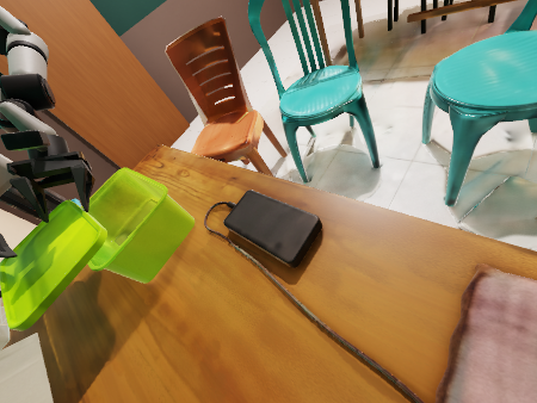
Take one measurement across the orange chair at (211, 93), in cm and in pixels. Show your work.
Actual size ≈ 83.7 cm
Endpoints: (184, 33), (244, 164)
Size in the image = √((244 - 184)² + (164 - 33)²) = 144 px
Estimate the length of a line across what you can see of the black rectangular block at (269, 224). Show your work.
Actual size ≈ 7.8 cm
Endpoints: (256, 246), (283, 202)
Size in the image = √((283 - 256)² + (246 - 202)²) = 52 px
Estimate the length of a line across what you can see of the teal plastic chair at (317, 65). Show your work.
Actual size ≈ 39.8 cm
Endpoints: (272, 74), (355, 59)
Size in the image = √((355 - 272)² + (74 - 59)²) = 84 px
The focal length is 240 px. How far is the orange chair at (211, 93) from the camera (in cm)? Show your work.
Depth = focal length · actual size / size in the image = 240 · 83.7 / 144 = 139.5 cm
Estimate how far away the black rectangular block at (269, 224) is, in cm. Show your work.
Depth = focal length · actual size / size in the image = 240 · 7.8 / 52 = 36.0 cm
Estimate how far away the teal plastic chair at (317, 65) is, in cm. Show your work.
Depth = focal length · actual size / size in the image = 240 · 39.8 / 84 = 113.7 cm
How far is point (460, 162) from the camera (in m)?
0.825
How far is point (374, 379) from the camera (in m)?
0.223
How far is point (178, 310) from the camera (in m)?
0.362
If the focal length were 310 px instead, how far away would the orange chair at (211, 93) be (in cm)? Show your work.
Depth = focal length · actual size / size in the image = 310 · 83.7 / 144 = 180.2 cm
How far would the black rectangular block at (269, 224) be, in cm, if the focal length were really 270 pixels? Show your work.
Depth = focal length · actual size / size in the image = 270 · 7.8 / 52 = 40.5 cm
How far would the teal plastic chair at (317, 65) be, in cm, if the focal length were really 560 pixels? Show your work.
Depth = focal length · actual size / size in the image = 560 · 39.8 / 84 = 265.3 cm
